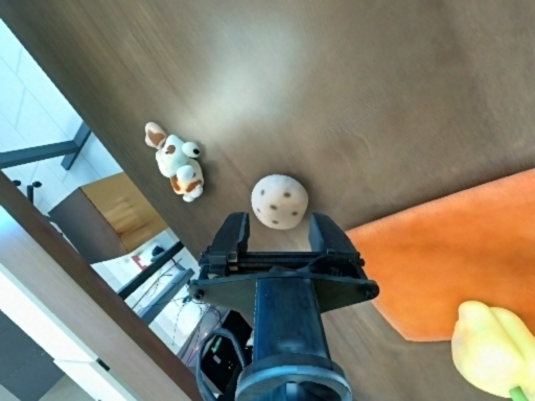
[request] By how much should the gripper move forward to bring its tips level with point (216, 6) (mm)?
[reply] 69 mm
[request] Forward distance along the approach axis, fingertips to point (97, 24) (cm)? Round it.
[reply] 12 cm
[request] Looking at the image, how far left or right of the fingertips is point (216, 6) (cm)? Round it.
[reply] 5 cm left
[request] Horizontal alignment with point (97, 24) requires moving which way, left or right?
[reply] left
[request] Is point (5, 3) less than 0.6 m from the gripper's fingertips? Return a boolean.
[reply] true
